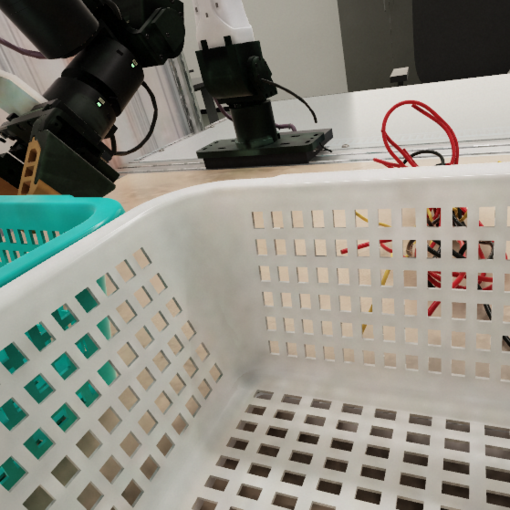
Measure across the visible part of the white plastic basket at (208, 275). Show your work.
Actual span ≈ 13.8 cm
Edge pixels: (315, 172), (315, 503)
Apparent span = 503 - 172 = 331 px
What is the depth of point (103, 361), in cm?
15.8
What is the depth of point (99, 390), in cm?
15.5
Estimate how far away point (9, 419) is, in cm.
17.5
